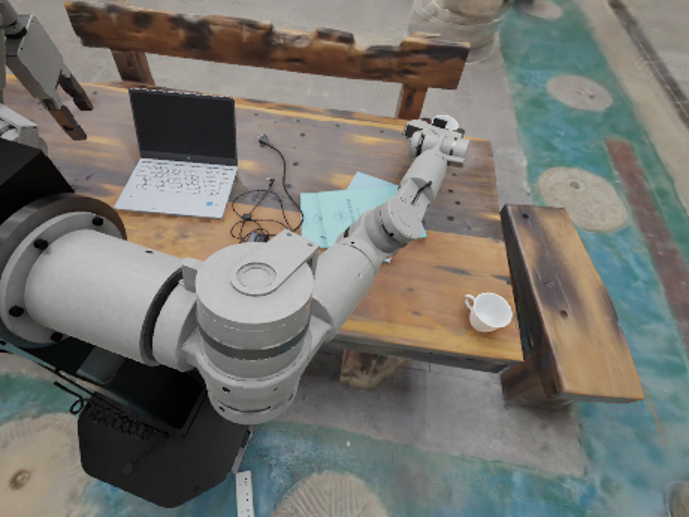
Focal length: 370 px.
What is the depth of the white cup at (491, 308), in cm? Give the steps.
Physical span ≈ 9.7 cm
Endpoints: (469, 315), (508, 304)
Span in the image = √((508 − 469)² + (315 − 304)²) = 41 px
Distance from the camera = focal length × physical span ÷ span in the image = 370 × 9.7 ÷ 41 = 87.5 cm
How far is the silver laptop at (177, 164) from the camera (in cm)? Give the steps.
Physical span ≈ 36.9 cm
Endpoints: (173, 214), (185, 92)
Span in the image = √((185 − 173)² + (214 − 92)²) = 123 px
Distance from the camera = focal length × physical span ÷ span in the image = 370 × 36.9 ÷ 123 = 111.0 cm
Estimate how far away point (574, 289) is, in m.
1.370
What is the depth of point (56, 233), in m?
0.374
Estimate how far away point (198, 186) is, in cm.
114.2
